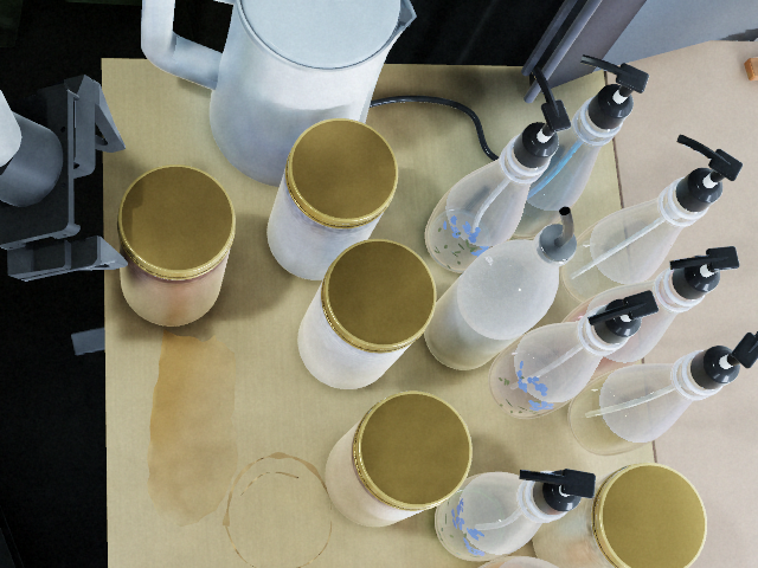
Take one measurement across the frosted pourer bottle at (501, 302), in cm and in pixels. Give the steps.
Actual size ≈ 6.9 cm
Edges: (470, 265), (525, 331)
Size in pixels = √((525 − 470)² + (331 − 265)²) = 86 px
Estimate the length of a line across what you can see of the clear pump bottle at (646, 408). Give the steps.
Actual size ≈ 6.4 cm
Edges: (623, 367), (661, 434)
Size in pixels = √((661 − 623)² + (434 − 367)²) = 77 px
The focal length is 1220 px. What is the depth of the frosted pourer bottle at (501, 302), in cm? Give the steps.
Distance = focal length × actual size ÷ size in pixels = 1220 × 6.9 ÷ 86 = 97.9 cm
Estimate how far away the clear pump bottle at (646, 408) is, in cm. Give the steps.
Distance = focal length × actual size ÷ size in pixels = 1220 × 6.4 ÷ 77 = 101.4 cm
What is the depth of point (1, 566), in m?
1.773
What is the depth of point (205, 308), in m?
1.066
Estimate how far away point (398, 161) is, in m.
1.170
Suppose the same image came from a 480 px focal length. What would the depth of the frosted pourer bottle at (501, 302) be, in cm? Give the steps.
Distance = focal length × actual size ÷ size in pixels = 480 × 6.9 ÷ 86 = 38.5 cm
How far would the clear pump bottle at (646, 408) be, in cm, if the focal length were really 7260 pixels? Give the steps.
Distance = focal length × actual size ÷ size in pixels = 7260 × 6.4 ÷ 77 = 603.4 cm
